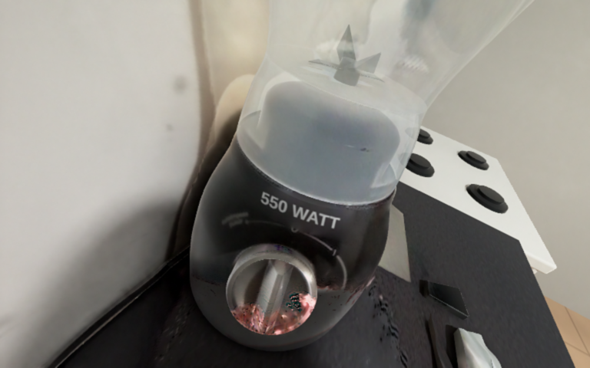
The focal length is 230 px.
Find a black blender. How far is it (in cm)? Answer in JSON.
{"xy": [275, 290], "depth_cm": 12.2}
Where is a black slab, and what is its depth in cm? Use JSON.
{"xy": [443, 299], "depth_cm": 27.9}
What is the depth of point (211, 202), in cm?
15.8
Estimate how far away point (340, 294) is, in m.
0.159
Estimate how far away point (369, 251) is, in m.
0.159
